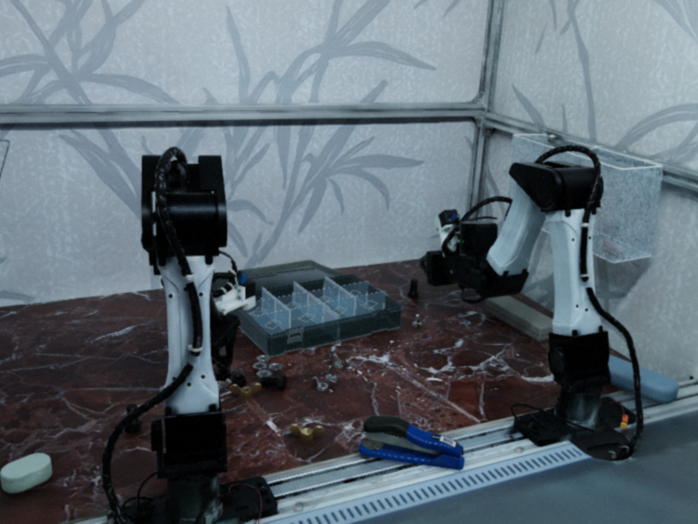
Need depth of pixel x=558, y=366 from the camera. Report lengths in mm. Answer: 1124
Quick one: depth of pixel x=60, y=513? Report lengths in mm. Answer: 936
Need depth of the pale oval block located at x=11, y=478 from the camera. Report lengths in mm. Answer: 956
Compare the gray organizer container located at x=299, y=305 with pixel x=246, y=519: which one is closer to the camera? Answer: pixel x=246, y=519
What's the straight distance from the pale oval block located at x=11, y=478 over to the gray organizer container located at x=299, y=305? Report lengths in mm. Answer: 650
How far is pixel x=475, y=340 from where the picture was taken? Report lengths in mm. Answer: 1448
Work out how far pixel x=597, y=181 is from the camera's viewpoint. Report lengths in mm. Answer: 1110
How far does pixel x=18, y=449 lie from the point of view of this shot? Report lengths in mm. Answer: 1055
